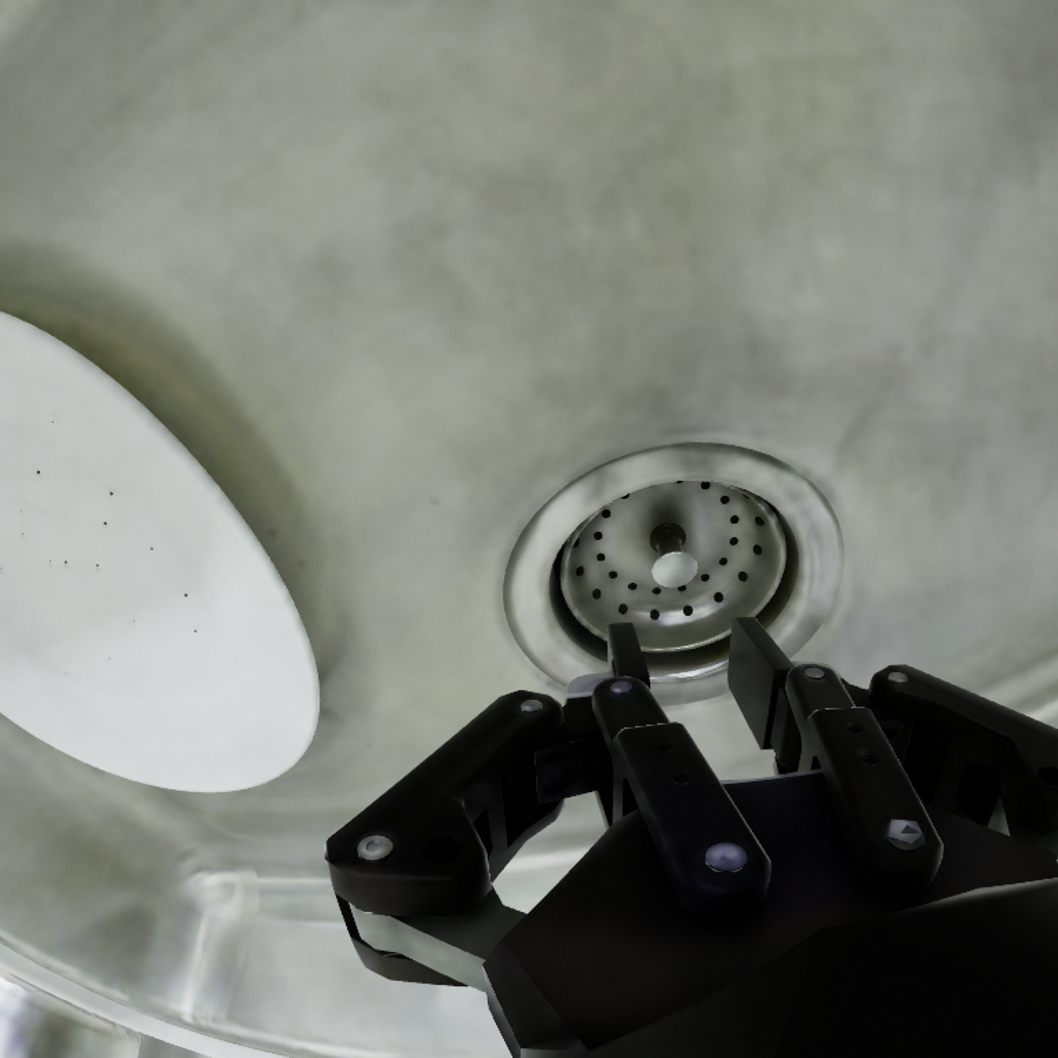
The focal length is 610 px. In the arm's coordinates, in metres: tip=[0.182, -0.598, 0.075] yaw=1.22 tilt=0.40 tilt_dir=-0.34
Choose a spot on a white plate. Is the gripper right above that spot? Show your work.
White plate: at (204, 655)
Spot straight below the gripper: (653, 523)
Offset right in the image ≈ -0.164 m
Offset up in the image ≈ -0.020 m
Image right, in the arm's axes = (cos(yaw), sin(yaw)) = (cos(1.22), sin(1.22)) = (0.344, 0.939)
Image up, in the arm's axes = (-sin(yaw), cos(yaw)) = (-0.939, 0.344)
Move = offset right · image right + offset up · image up = -0.164 · (0.344, 0.939) + (-0.020) · (-0.939, 0.344) = (-0.038, -0.161) m
New position = tip + move = (0.182, -0.598) + (-0.038, -0.161) = (0.144, -0.759) m
Length of the move = √((-0.038)² + (-0.161)²) = 0.165 m
Lined up (within 0.02 m)? 0.165 ≥ 0.02, so no
